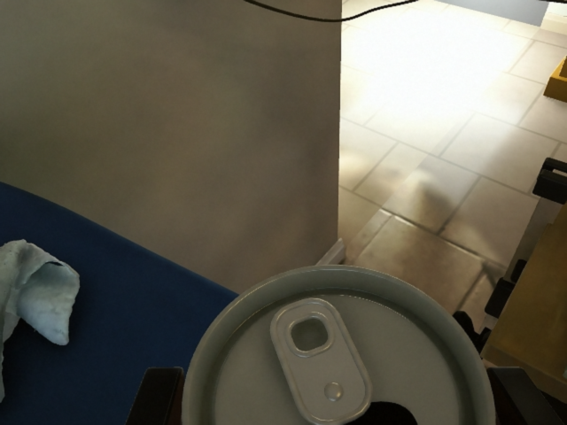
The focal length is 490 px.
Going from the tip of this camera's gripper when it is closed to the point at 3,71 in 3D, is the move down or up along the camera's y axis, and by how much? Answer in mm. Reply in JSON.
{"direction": "up", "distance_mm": 175}

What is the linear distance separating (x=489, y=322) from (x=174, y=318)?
462 millimetres

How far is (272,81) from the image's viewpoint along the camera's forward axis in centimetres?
81.2

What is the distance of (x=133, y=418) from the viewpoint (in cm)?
8.4

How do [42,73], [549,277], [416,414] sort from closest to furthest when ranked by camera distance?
1. [416,414]
2. [549,277]
3. [42,73]

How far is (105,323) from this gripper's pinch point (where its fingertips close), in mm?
236

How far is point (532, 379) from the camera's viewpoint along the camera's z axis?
1.269ft

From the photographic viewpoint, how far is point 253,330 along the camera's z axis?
0.315ft

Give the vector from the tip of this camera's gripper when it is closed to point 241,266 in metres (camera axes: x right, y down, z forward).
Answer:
(-0.098, 0.074, 0.900)

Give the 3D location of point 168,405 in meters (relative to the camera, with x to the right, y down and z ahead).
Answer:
(-0.021, 0.035, 0.087)

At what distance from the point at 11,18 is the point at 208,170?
0.373m

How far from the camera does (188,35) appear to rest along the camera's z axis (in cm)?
62.9

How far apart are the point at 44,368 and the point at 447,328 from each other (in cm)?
27.0

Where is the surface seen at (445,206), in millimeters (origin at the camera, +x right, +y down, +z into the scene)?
(511, -18, 1534)

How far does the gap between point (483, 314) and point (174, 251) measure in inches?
34.26

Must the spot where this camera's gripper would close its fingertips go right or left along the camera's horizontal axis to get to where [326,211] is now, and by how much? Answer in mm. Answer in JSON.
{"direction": "right", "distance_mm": 98}

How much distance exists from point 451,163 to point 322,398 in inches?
66.54

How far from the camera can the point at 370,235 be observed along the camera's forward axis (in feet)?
4.846

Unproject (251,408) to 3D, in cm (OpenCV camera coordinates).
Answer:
(-0.6, 3.4, 8.5)

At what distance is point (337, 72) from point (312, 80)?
0.289ft

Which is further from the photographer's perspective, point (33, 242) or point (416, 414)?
point (33, 242)

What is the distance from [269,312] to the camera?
3.89 inches

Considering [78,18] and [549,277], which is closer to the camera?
[549,277]

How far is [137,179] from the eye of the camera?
2.198 feet

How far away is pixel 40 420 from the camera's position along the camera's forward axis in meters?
0.266

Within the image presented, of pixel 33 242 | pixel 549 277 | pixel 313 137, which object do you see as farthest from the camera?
pixel 313 137

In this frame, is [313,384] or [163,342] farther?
[163,342]
